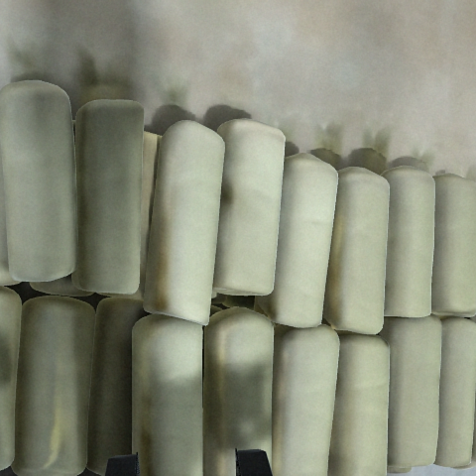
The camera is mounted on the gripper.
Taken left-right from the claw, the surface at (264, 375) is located 0.029 m right.
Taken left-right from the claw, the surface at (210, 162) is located 0.010 m right.
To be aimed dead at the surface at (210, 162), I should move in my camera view up.
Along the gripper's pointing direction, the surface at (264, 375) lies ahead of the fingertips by 0.041 m.
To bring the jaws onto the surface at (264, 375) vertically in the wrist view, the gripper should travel 0.005 m up.
